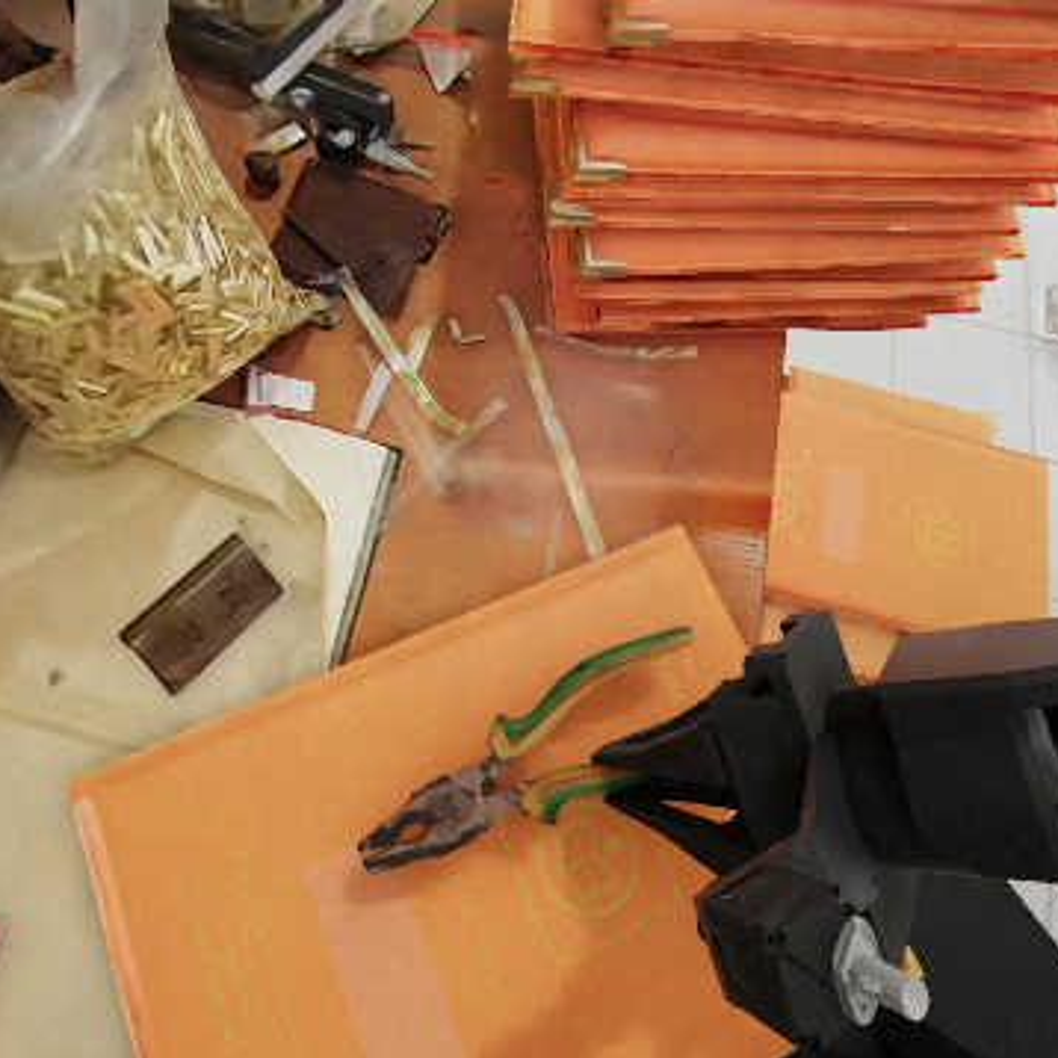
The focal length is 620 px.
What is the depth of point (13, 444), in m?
0.36
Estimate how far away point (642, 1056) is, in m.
0.28
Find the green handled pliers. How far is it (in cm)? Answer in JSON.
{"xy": [447, 805], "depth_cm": 26.2}
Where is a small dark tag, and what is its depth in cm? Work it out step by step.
Pixel: (208, 622)
Endpoints: (145, 666), (258, 558)
Size in pixels = √((258 − 145)² + (666 − 558)²) = 156 px
Physical size ≈ 7.9 cm
Depth = focal length × physical size / size in pixels = 620 × 7.9 / 156 = 31.4 cm
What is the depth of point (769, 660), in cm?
19.3
